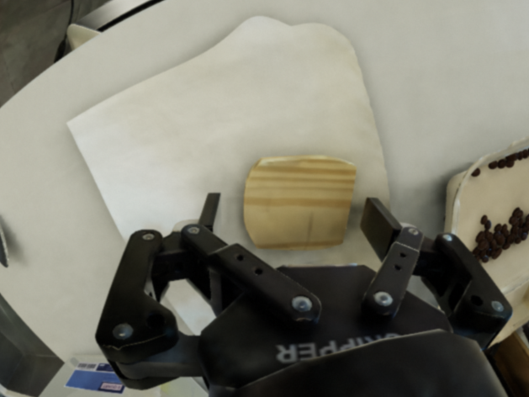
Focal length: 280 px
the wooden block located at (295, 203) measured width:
3 inches
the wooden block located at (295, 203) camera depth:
7 inches
